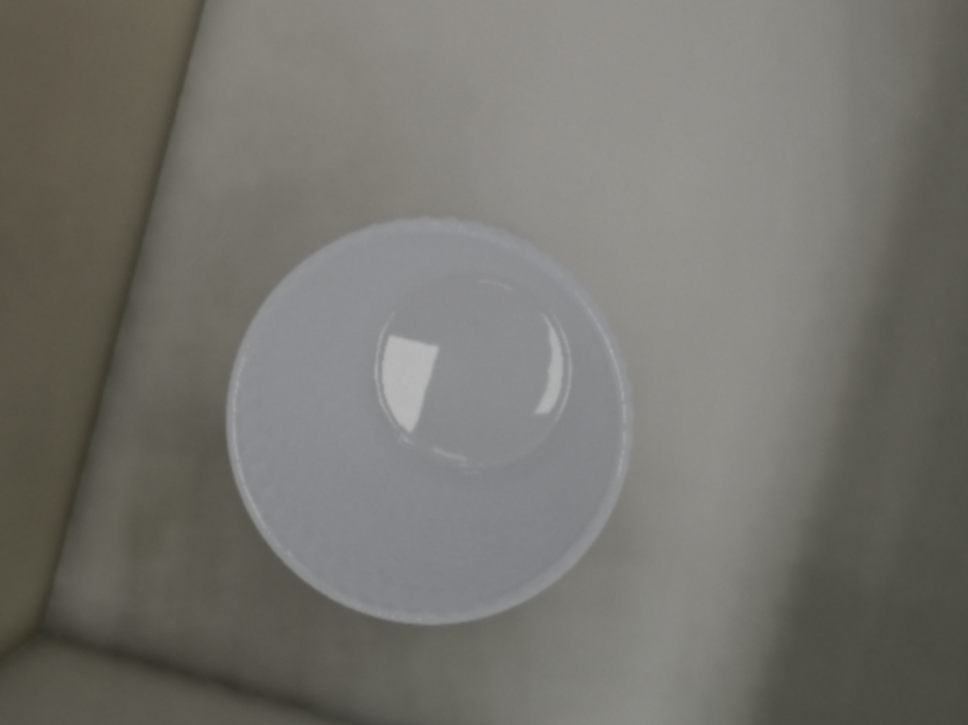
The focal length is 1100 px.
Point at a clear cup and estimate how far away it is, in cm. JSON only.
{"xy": [355, 420], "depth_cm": 27.9}
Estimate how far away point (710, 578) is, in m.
0.308
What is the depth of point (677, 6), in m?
0.304
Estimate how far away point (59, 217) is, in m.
0.260
